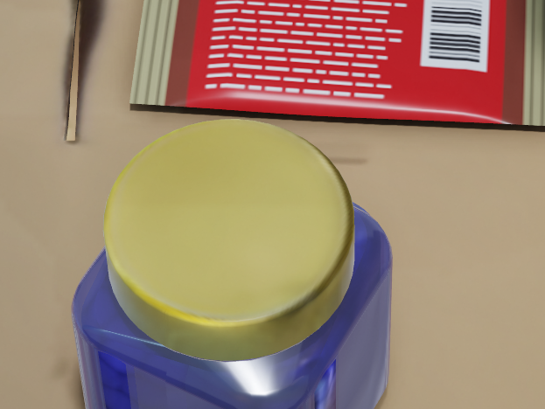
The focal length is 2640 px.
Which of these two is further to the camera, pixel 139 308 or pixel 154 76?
pixel 154 76

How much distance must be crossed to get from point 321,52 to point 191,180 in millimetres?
129

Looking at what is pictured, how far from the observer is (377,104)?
716 millimetres

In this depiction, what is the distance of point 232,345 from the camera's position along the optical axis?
588 millimetres

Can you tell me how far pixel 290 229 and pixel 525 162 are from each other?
0.135m

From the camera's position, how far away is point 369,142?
71.8cm

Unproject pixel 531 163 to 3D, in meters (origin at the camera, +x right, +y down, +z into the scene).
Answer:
(0.070, -0.011, 0.713)

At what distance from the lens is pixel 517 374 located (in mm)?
675

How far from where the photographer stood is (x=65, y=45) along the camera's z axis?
0.735 meters

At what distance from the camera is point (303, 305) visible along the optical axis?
23.02 inches

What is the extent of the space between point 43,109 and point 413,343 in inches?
4.91

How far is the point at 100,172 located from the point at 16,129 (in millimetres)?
27

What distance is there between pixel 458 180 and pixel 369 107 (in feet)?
0.103

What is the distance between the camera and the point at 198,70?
72.2cm

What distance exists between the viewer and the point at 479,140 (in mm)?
718

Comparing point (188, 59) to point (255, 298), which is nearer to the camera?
point (255, 298)

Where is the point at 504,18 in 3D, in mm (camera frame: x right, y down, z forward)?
(64, -52, 733)

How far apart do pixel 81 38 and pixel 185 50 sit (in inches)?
1.22

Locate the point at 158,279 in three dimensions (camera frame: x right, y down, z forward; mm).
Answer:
(-25, 17, 588)

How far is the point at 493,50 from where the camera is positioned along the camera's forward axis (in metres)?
0.726

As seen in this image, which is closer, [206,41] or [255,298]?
[255,298]
